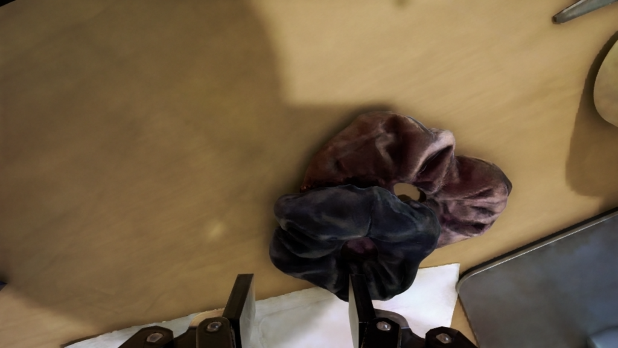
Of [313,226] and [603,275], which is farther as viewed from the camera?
[603,275]

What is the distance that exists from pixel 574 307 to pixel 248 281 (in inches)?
10.88

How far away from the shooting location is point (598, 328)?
1.014 feet

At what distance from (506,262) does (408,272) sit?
3.38 inches

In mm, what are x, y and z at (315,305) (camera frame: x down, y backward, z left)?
(93, -256, -5)

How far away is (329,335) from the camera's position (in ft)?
0.91

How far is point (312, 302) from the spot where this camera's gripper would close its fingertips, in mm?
89

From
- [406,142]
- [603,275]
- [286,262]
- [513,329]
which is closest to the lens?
[406,142]

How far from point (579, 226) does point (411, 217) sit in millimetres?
143

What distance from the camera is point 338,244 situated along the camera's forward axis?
20.2 cm

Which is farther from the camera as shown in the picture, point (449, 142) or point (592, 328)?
point (592, 328)

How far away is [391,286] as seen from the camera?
216 mm

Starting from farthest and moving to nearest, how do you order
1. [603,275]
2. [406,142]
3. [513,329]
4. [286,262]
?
[513,329], [603,275], [286,262], [406,142]

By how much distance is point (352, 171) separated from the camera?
0.596 ft

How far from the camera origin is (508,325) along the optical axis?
0.950 ft

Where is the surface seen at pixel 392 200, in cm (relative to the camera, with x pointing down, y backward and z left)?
(1.3, -17.5, -4.0)

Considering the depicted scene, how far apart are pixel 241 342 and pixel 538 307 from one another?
25.4 centimetres

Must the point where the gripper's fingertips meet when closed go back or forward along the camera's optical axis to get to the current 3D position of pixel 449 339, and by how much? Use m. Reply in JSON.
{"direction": "back", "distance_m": 0.055}

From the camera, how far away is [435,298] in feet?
0.88

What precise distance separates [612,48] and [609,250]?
0.15 metres

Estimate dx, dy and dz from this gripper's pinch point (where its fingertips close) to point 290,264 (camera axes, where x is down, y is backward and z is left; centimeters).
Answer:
(-0.4, -3.3, 0.7)

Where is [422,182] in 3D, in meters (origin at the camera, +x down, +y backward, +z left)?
(0.005, -0.194, -0.060)

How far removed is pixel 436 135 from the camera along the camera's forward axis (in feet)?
0.58

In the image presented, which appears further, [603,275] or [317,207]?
[603,275]

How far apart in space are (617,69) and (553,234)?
12.1 centimetres

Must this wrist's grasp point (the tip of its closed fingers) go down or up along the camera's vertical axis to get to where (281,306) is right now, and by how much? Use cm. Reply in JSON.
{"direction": "down", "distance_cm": 3.6}

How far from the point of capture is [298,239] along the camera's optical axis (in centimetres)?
19.6
